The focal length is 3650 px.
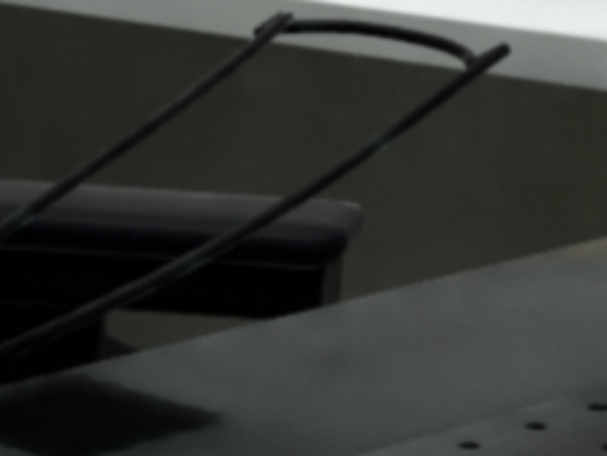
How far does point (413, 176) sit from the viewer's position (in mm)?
2815

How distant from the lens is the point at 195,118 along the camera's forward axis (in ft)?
9.62

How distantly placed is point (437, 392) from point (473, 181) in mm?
1792

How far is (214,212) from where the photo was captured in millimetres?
1608

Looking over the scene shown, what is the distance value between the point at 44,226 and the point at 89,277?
0.03 meters

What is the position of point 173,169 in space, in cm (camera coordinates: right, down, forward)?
(-10.5, -4.8, 295.3)

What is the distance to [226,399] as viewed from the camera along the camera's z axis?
0.98 metres

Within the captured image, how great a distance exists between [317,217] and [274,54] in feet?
4.18

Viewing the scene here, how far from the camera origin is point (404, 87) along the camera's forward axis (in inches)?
110.46

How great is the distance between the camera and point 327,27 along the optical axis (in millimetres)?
1196

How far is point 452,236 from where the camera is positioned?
2.80m

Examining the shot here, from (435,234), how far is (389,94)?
113 millimetres

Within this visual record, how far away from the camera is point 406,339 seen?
3.440 ft

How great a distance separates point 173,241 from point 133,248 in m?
0.02

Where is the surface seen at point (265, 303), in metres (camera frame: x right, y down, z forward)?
(-0.017, 0.033, 1.604)

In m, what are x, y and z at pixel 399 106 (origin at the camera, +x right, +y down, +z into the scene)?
(0.074, -0.093, 2.811)

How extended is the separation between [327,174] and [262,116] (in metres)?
1.81

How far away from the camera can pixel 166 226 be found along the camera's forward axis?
5.233ft
